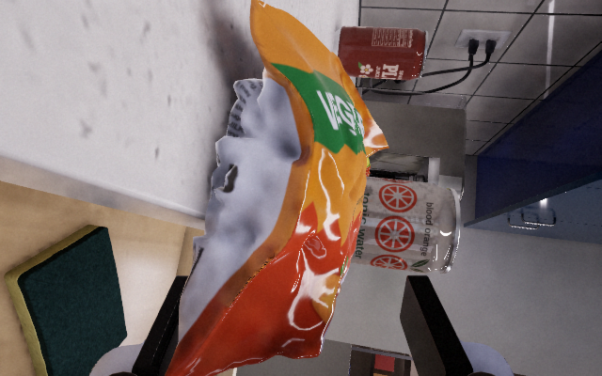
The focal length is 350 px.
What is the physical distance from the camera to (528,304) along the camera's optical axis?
1584mm

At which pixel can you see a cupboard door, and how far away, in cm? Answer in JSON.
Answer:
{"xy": [566, 232], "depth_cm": 141.7}

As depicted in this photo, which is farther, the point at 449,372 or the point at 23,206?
the point at 23,206

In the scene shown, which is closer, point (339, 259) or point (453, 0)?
point (339, 259)

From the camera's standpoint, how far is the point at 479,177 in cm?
169.2

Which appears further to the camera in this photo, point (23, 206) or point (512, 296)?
point (512, 296)

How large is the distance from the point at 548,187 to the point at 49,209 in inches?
49.33

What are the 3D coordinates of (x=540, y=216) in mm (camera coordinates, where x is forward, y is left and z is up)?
(1201, -828, -99)

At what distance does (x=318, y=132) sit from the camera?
9.6 centimetres

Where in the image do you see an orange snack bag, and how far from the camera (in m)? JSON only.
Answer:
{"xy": [240, 318], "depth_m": 0.091}

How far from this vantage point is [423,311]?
0.344ft

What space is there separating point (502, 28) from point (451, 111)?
0.241 meters

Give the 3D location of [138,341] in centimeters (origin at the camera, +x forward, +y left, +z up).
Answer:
(34.9, 16.3, -15.5)

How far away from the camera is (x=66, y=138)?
0.054 metres

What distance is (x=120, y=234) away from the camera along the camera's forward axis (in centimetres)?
30.4

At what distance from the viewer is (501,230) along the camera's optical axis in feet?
5.251

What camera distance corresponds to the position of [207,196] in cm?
10.8

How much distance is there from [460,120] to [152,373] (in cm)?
92.4

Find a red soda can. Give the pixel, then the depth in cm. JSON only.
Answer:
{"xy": [397, 43], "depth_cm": 38.7}

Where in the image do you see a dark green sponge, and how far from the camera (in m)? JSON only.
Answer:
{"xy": [62, 275], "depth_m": 0.226}

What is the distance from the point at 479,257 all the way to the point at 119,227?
1711mm
